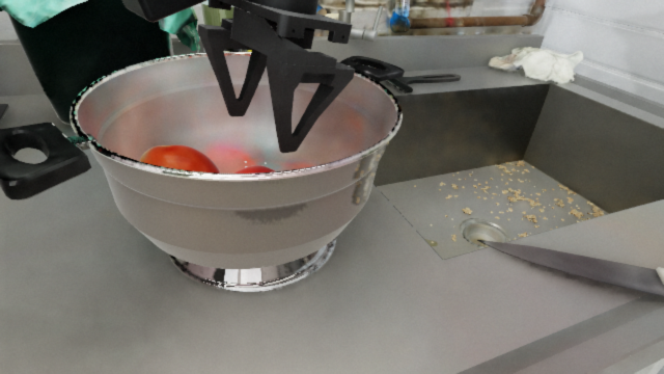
Query: Pick the nearer of the kitchen knife @ [554, 258] and the black sink scraper @ [434, 78].
Result: the kitchen knife
Query: Which is closer to where the photo was taken from, the surface at [623, 241] or the white cloth rag @ [561, 72]?
Result: the surface at [623, 241]
Query: Depth reading at the tap handle @ [371, 35]?
Result: 75 centimeters
Query: So how much further back is the surface at [170, 106] than the surface at [240, 321], then?
Result: 8 centimeters
Query: Let me know the depth of the surface at [98, 203].
Result: 41 centimeters
Query: Tell me how far it is between the surface at [170, 106] and the kitchen knife @ [554, 258].
Result: 39 centimeters
Query: How far do you reckon the surface at [98, 203] is from the white cloth rag @ [561, 72]?
Result: 94 centimeters
Query: Of the surface at [584, 313] and the surface at [43, 352], which sits deeper in the scene?
Result: the surface at [584, 313]
